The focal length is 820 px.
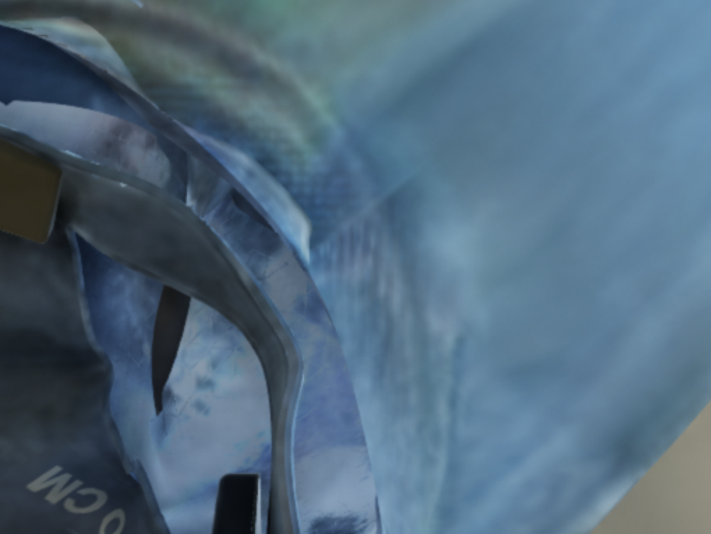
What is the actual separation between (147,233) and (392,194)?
0.146 ft

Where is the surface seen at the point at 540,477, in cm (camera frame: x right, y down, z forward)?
(2.2, 2.6, 10.4)

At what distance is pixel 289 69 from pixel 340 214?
2.9 centimetres

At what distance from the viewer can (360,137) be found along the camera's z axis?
13.6 centimetres

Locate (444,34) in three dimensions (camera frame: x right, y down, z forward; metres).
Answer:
(0.014, -0.038, 0.131)

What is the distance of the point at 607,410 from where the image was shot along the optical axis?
0.329ft

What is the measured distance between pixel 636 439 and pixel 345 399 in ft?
0.269

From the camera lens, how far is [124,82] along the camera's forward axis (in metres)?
0.152

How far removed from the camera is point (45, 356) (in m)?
0.167

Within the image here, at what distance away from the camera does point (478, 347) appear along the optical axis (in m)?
0.115

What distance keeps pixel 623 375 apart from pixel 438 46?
0.060m

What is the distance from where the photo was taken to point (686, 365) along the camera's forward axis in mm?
95

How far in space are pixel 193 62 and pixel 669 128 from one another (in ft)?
0.279

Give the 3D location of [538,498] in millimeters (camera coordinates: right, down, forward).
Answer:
(22, 28, 103)

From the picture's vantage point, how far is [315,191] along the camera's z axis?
5.49 inches

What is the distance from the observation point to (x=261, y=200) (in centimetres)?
14.5

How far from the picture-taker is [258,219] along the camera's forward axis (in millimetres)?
165
